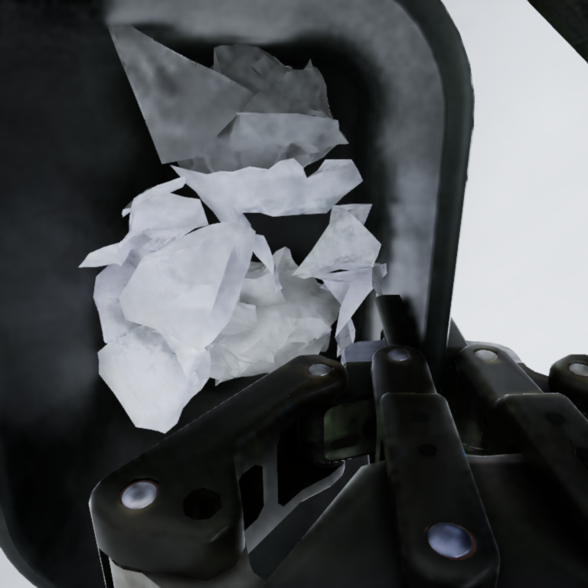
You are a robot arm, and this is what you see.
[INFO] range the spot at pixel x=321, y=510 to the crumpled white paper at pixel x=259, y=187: 0.125 meters.
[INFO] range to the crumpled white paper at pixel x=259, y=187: 0.212 meters.
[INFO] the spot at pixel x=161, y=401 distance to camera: 0.219 meters.
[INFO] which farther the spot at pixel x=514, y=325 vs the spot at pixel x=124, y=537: The spot at pixel x=514, y=325.
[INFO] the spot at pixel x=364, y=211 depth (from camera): 0.207 meters.
